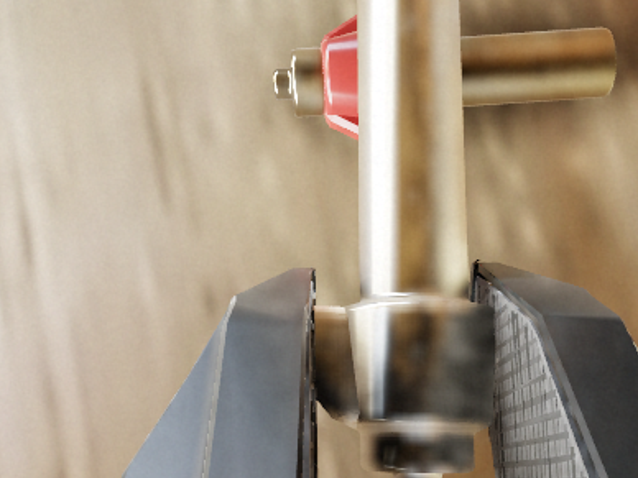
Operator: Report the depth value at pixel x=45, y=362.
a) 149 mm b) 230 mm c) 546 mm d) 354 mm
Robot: a) 149 mm
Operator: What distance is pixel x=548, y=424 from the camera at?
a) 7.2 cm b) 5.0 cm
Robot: a) 7.2 cm
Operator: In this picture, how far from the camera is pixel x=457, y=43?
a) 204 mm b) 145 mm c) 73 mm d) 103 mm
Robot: d) 103 mm
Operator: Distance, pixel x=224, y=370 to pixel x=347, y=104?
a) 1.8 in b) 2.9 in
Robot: b) 2.9 in
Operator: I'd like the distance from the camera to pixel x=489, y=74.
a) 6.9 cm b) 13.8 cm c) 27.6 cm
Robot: b) 13.8 cm
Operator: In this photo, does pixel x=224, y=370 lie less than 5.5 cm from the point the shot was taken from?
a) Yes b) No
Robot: b) No
